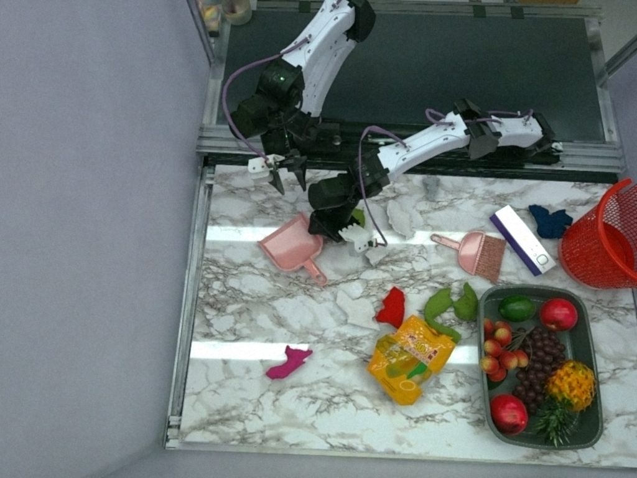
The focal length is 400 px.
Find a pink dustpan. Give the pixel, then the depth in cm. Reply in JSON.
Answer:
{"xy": [288, 238], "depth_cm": 106.4}

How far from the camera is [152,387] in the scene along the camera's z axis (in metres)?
0.89

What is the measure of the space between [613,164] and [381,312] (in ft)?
2.61

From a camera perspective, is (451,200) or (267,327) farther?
(451,200)

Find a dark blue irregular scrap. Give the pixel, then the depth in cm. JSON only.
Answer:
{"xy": [545, 225], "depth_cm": 106.0}

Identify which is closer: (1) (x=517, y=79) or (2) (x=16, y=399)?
(2) (x=16, y=399)

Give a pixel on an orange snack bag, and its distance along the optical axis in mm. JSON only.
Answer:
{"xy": [410, 370], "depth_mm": 902}

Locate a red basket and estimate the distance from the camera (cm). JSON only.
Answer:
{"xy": [593, 242], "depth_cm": 88.5}

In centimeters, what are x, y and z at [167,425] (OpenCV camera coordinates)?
(-36.5, 44.9, 97.0)

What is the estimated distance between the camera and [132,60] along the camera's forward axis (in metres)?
0.75

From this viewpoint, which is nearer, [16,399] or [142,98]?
[16,399]

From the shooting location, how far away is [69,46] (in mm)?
566

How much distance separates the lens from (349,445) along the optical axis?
92.1 centimetres

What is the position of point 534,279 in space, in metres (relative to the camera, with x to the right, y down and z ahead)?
(0.557, 0.103, 1.037)

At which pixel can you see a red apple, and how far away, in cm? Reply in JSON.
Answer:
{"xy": [560, 320], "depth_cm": 94.2}

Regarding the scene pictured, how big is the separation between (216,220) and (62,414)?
0.59 meters

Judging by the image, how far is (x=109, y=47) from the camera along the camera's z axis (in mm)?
666

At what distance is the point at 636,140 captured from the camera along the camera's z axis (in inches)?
42.90

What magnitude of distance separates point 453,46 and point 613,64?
1.529ft

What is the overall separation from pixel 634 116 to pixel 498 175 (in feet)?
1.30

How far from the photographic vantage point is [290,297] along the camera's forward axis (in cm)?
102.1

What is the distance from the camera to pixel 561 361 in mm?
924
